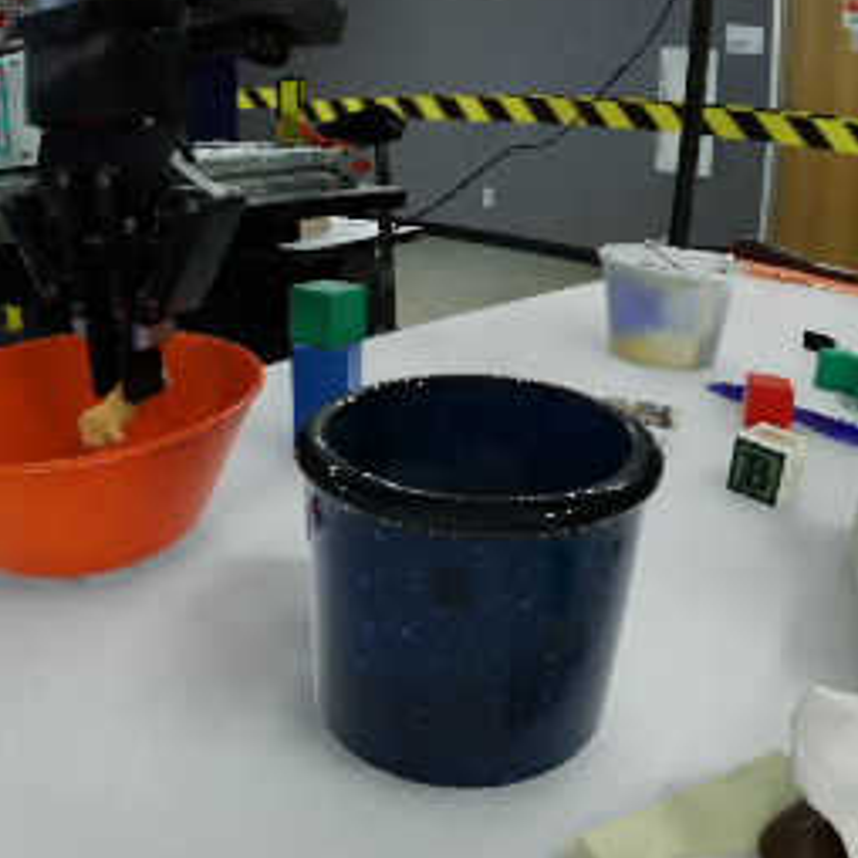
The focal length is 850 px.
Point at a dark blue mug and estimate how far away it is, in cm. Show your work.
Position in the image: (464, 680)
Edges: (311, 590), (634, 571)
Apparent size = sqrt((634 - 311)**2 + (590 - 571)**2) = 324 px
Physical size ~ 9.0 cm
Depth = focal length * physical size / apparent size = 850 * 9.0 / 324 = 23.6 cm
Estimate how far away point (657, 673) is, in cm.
28.6
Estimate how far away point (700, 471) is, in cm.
44.1
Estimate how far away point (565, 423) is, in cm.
26.9
